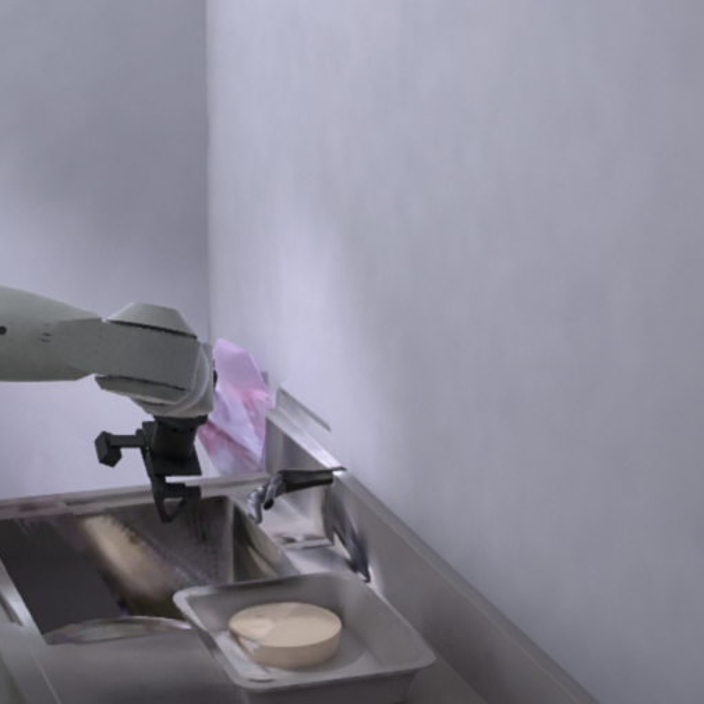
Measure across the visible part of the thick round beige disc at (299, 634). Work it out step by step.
Actual span ≈ 14.6 cm
Edges: (230, 634), (339, 634)
Span in the image = 339 − 230 = 109 px
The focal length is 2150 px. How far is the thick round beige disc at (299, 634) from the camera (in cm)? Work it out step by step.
Distance = focal length × actual span / span in the image = 2150 × 14.6 / 109 = 288.0 cm
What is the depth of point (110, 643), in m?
2.943
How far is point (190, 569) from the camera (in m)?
3.528
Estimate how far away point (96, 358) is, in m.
2.385
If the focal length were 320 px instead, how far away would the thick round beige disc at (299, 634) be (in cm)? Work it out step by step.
Distance = focal length × actual span / span in the image = 320 × 14.6 / 109 = 42.9 cm
